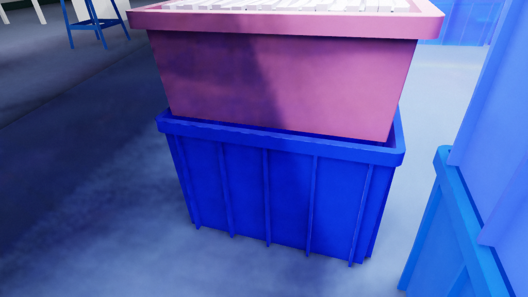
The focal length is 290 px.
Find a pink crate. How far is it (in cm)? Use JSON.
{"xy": [367, 77], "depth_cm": 43.1}
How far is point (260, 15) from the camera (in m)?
0.406
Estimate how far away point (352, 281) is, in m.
0.616
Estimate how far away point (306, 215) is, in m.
0.616
